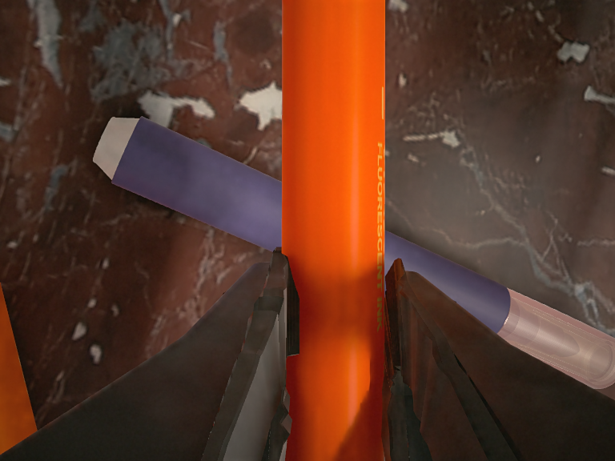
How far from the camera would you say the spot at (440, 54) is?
around 0.164 meters
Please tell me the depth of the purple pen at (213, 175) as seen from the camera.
around 0.138 meters
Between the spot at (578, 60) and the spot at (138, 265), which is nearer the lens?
the spot at (138, 265)
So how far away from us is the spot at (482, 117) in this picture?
around 0.168 meters
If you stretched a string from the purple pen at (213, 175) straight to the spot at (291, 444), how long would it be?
around 0.062 meters
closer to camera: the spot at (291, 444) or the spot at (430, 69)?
the spot at (291, 444)
